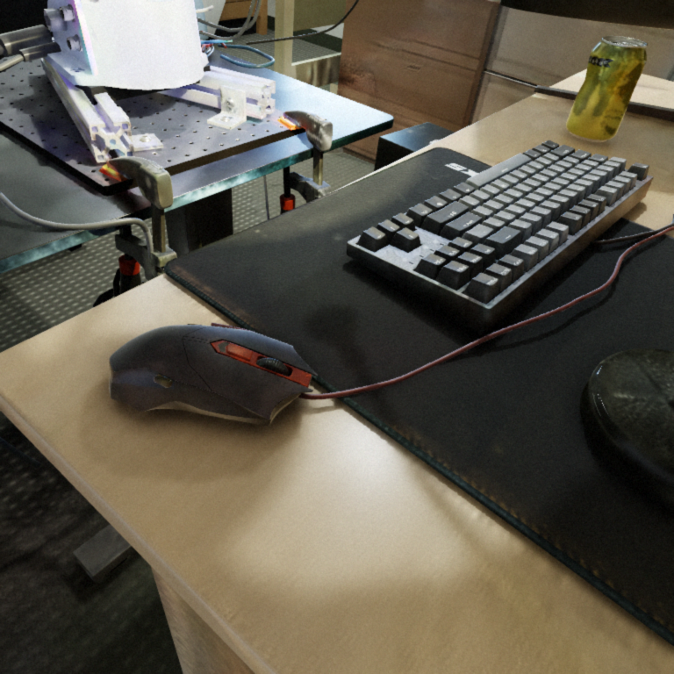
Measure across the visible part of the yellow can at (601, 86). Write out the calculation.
Real size ~ 6.2 cm
Edges: (584, 80), (630, 96)
Size in pixels = sqrt((630 - 584)**2 + (96 - 80)**2) = 49 px
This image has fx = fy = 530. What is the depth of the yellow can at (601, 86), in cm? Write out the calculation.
Depth = focal length * real size / size in pixels = 530 * 6.2 / 49 = 67.1 cm
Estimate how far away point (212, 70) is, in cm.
70.8
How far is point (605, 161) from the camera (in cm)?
57.4
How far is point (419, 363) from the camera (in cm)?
35.5
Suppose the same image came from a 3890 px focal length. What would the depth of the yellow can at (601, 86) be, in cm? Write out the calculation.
Depth = focal length * real size / size in pixels = 3890 * 6.2 / 49 = 492.2 cm
